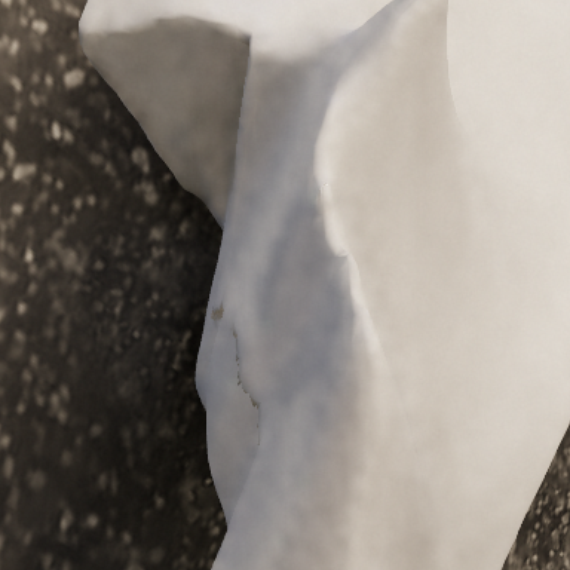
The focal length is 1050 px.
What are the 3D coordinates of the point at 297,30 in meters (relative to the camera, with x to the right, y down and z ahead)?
(0.002, -0.031, 0.131)

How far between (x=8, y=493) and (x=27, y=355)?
0.080ft

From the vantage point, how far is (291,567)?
10.8cm

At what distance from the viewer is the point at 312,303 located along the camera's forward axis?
107 mm

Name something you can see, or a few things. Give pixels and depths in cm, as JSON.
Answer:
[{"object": "white crumpled paper", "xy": [356, 420], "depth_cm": 9.6}]

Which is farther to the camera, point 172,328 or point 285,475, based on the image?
point 172,328

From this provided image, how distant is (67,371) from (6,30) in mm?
60

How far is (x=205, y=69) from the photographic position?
145 millimetres

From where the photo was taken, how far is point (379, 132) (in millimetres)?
107

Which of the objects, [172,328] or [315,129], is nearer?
[315,129]

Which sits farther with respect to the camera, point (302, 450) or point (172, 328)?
point (172, 328)

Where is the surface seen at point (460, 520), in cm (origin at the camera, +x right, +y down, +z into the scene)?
(2.6, 3.5, 15.3)

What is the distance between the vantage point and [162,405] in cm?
20.3

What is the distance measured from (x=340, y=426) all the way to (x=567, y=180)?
3.33 inches

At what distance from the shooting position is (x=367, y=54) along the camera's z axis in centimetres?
10.3

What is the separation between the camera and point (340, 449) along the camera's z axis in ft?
0.322

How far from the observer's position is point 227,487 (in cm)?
15.9

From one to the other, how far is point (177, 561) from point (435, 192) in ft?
0.370
